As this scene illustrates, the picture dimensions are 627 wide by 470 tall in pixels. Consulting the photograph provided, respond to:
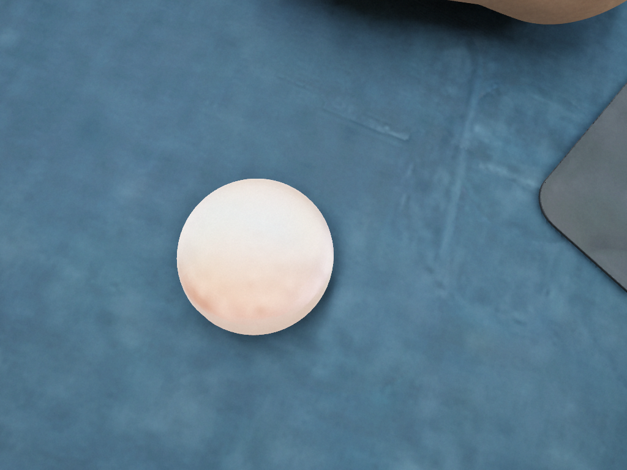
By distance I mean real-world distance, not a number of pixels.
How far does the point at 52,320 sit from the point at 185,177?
85 mm

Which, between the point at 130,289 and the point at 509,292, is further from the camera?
the point at 509,292

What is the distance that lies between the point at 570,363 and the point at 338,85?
18.2 cm

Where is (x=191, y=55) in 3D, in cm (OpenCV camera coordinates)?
(-6.4, -9.5, 21.8)

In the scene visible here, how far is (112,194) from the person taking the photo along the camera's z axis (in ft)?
0.639

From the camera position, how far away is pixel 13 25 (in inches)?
8.29

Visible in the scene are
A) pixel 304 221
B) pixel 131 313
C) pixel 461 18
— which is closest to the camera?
pixel 304 221

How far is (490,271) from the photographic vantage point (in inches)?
8.19

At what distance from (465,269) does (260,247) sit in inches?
4.54

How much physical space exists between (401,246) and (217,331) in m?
0.096

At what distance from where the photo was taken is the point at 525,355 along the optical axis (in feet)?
0.653

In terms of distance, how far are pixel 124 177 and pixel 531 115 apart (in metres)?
0.220

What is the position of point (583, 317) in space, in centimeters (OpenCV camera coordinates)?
(13.5, 4.1, 20.8)

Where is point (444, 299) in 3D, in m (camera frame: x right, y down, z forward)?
(0.064, 0.031, 0.201)

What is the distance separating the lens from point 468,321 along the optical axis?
7.87 inches

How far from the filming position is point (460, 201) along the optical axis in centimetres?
21.6

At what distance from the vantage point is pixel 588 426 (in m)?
0.194

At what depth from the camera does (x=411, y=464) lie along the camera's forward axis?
181 millimetres

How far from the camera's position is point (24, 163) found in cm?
19.4

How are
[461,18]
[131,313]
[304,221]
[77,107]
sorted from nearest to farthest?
[304,221] < [131,313] < [77,107] < [461,18]

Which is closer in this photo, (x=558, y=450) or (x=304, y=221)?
(x=304, y=221)

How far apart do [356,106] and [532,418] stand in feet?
0.576
